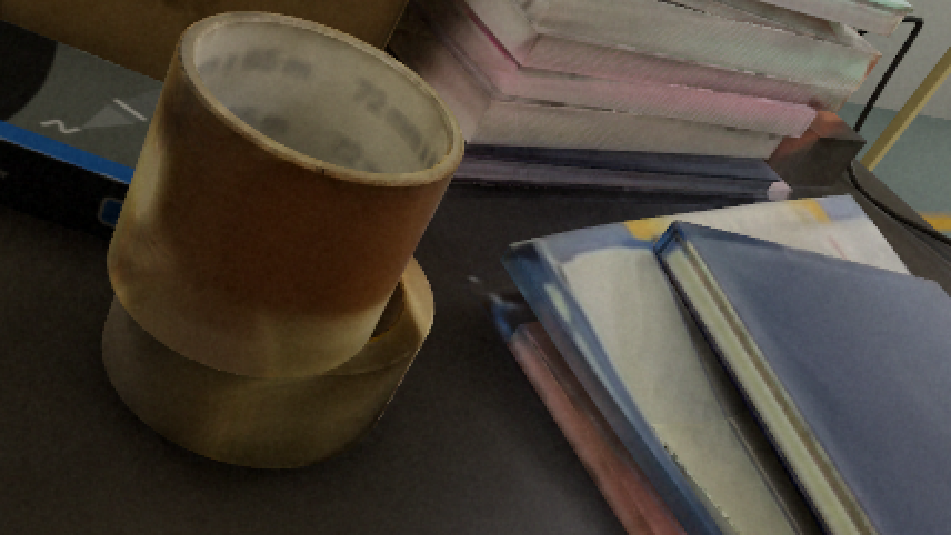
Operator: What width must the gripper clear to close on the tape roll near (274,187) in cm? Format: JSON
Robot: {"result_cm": 8.0}
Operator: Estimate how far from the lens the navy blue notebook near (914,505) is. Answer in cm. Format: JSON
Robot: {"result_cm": 36.3}
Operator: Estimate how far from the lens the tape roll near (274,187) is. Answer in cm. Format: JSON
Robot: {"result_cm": 24.1}
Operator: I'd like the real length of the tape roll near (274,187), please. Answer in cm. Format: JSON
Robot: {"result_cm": 11.3}
